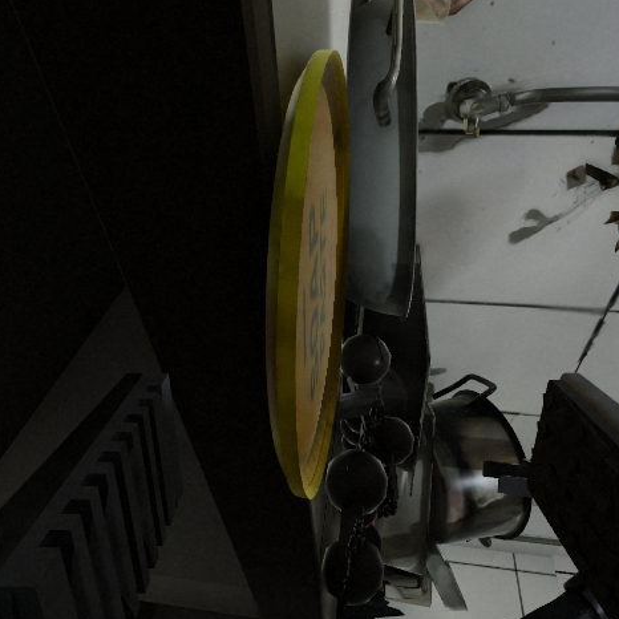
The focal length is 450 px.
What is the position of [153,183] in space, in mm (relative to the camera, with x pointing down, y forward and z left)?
(-26, 95, 32)

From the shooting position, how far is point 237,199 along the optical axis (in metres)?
0.094

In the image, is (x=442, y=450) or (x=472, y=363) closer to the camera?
(x=442, y=450)

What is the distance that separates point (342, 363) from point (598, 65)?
57.2cm

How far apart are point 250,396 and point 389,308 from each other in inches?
12.60

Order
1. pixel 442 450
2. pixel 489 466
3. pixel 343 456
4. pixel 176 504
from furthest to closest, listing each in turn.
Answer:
pixel 442 450
pixel 489 466
pixel 343 456
pixel 176 504

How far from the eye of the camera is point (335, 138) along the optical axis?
0.542 ft

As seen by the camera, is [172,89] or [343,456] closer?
[172,89]

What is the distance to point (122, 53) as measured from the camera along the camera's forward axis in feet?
0.258

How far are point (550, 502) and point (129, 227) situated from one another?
9.9cm

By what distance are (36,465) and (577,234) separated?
2.936ft

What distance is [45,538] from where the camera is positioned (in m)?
0.043

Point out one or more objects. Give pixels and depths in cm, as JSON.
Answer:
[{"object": "yellow printed lid", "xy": [310, 195], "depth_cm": 11.0}, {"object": "silver sink faucet", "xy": [611, 92], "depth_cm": 54.4}]

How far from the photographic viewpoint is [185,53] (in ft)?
0.253

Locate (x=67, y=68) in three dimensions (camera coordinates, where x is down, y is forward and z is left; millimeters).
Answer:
(-43, 82, 43)

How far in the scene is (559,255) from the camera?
0.775 metres

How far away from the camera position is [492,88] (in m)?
0.624

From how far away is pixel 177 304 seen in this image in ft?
0.384
